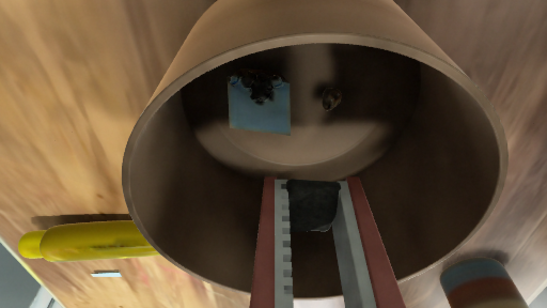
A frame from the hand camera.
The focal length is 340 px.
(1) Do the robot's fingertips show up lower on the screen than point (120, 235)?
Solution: no
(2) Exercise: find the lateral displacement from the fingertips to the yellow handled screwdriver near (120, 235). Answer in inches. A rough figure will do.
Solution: left by 4
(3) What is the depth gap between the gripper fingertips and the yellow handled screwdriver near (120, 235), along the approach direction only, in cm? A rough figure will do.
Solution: 3
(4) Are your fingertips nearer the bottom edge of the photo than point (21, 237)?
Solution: no
